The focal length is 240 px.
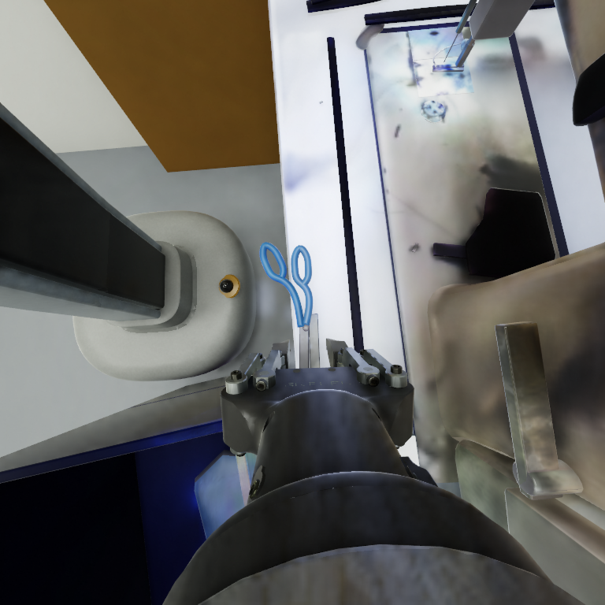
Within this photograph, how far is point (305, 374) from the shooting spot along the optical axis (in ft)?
0.433

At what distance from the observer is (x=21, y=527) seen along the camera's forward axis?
1.243ft

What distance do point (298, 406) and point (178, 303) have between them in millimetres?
666

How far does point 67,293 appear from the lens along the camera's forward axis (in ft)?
1.158

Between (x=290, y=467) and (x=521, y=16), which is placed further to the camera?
(x=521, y=16)

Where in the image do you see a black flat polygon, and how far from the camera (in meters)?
(508, 228), 0.257 meters

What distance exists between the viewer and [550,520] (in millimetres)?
121

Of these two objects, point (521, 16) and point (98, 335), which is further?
point (98, 335)

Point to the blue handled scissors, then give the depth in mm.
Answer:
(305,331), 248 mm

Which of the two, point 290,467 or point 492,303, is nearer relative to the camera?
point 290,467

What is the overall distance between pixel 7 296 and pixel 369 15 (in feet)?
1.928

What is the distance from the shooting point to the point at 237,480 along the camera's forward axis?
0.502 meters

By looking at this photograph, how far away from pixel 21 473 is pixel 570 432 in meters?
0.519

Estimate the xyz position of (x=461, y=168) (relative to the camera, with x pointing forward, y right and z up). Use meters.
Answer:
(0.276, 0.181, 0.153)

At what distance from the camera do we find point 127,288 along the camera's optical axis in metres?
0.490

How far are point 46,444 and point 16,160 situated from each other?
42.5cm

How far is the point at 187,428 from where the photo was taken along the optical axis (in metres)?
0.292

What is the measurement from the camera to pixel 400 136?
0.284 m

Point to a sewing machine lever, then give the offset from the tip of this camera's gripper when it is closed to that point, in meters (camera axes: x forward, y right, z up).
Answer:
(525, 368), offset (-0.109, 0.110, 0.004)

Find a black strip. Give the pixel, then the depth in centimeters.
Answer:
[341, 163], 27.8 centimeters

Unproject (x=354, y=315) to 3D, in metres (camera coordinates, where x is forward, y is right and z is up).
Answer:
(0.252, 0.054, -0.014)
